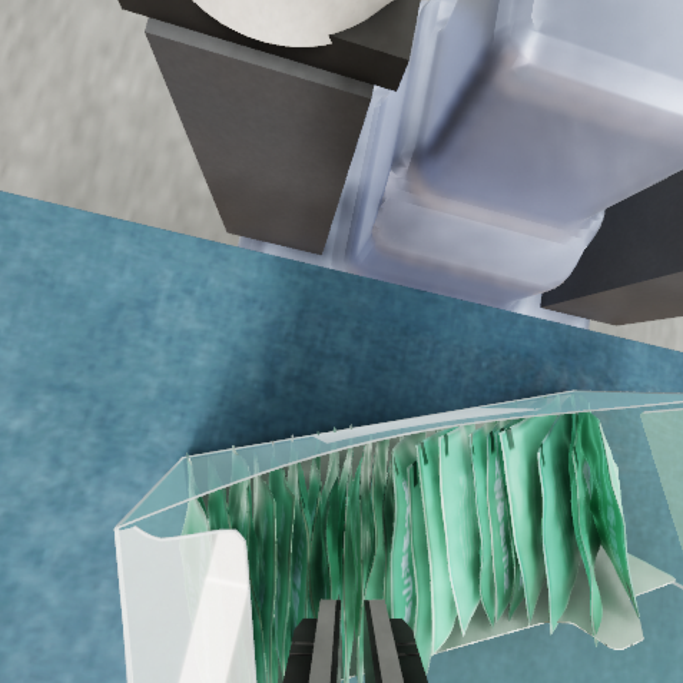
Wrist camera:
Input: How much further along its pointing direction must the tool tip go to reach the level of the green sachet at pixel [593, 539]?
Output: About 10 cm.
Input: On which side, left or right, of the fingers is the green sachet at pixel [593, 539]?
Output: Right.
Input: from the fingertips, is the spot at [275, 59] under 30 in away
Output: Yes.
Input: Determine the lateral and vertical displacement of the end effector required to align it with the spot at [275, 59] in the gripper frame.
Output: 4 cm to the left, then 27 cm up.
